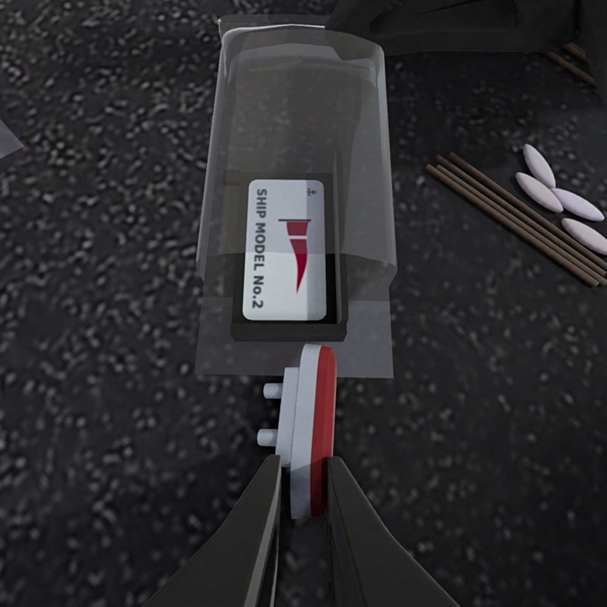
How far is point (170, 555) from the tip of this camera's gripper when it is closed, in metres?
0.045

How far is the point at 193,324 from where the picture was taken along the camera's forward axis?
0.430 ft

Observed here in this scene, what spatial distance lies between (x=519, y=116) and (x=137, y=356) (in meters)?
0.170

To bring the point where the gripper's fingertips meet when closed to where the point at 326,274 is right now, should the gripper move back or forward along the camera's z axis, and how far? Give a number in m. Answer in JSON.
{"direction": "forward", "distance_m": 0.029}

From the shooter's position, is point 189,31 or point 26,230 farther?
point 189,31

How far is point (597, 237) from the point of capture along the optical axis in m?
0.139

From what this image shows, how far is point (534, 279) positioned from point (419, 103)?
83 mm

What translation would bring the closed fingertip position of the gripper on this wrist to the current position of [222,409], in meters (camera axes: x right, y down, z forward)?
(-0.025, -0.011, 0.020)

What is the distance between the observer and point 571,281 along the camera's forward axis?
5.42 inches

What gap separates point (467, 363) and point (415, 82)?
0.383 feet

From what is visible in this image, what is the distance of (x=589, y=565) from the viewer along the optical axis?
110 mm

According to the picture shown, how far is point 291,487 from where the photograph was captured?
9.9 cm

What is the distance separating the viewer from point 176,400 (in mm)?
123

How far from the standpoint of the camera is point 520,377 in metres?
0.127

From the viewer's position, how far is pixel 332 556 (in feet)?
0.284

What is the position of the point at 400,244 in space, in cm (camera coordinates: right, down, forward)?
(3.4, -2.1, 14.1)

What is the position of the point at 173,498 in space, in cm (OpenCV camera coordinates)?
(-3.7, 5.6, 11.4)

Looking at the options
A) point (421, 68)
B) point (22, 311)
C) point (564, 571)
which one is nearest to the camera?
point (564, 571)

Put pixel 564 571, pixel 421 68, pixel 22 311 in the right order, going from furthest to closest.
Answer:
pixel 421 68 > pixel 22 311 > pixel 564 571

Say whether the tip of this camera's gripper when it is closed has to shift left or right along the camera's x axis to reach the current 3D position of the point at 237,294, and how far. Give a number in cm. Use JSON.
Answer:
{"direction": "left", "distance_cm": 2.1}

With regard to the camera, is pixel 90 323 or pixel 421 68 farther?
pixel 421 68

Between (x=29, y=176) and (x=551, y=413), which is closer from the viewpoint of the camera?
(x=551, y=413)

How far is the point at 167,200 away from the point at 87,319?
5.0 cm

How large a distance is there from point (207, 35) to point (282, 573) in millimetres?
202

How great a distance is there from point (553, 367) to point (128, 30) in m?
0.212

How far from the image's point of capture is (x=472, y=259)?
140 mm

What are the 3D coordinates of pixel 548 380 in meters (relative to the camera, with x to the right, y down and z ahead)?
(0.077, 0.024, 0.127)
